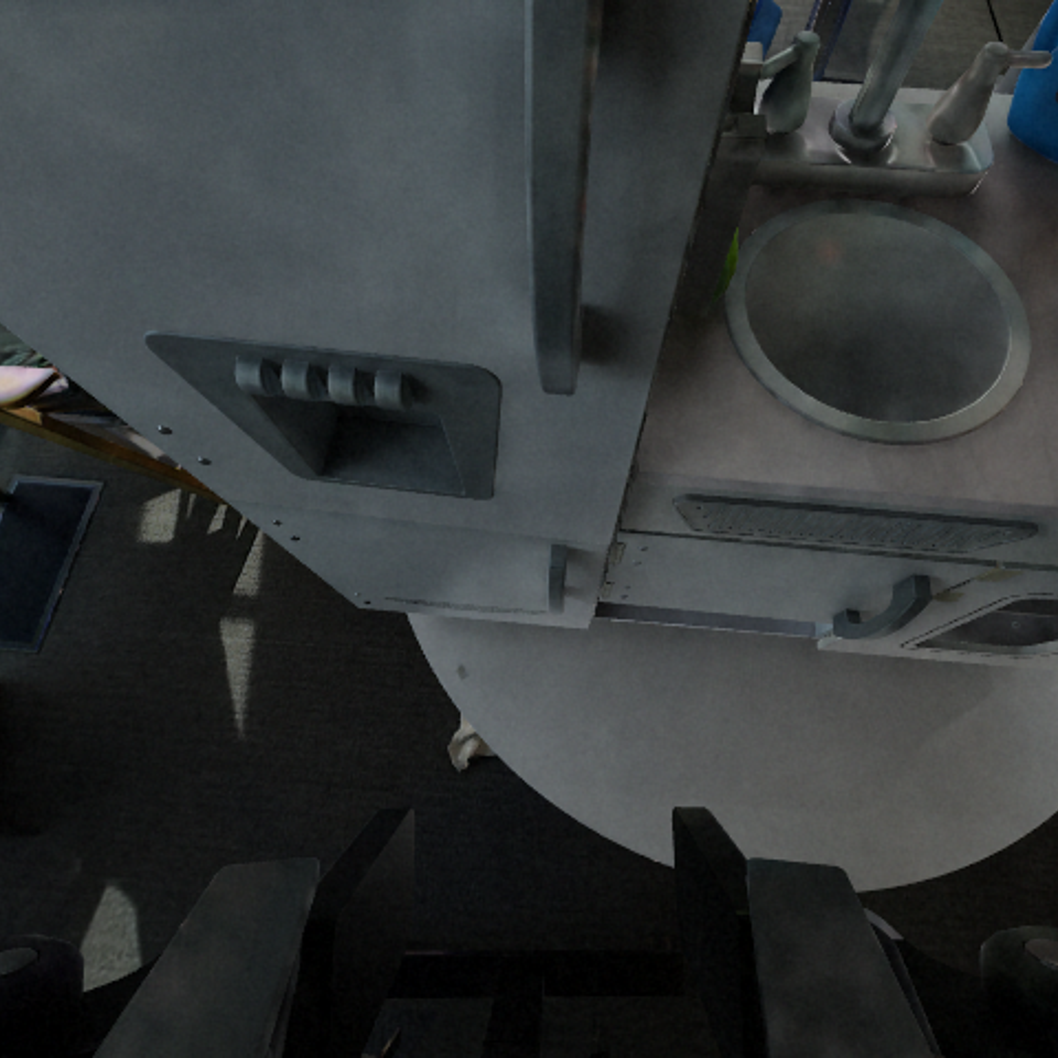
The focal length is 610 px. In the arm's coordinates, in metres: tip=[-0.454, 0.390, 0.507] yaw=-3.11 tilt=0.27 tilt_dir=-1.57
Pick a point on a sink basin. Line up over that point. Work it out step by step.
Sink basin: pixel (849, 342)
Going straight down, the gripper lands at: (553, 779)
Offset right in the image ≈ 0.196 m
Offset up in the image ≈ 0.274 m
Image right, in the arm's axes = (cos(yaw), sin(yaw)) = (cos(-3.11), sin(-3.11)) = (-1.000, -0.032)
Image up, in the arm's axes = (-sin(yaw), cos(yaw)) = (0.032, -1.000)
Move = offset right * image right + offset up * image up = 0.196 * (-1.000, -0.032) + 0.274 * (0.032, -1.000) = (-0.187, -0.280) m
Target = tip + move = (-0.454, 0.390) + (-0.187, -0.280) = (-0.641, 0.110) m
Length of the move = sqrt((-0.187)^2 + (-0.280)^2) = 0.337 m
Lined up before the move (within 0.02 m)? 0.337 >= 0.02, so no
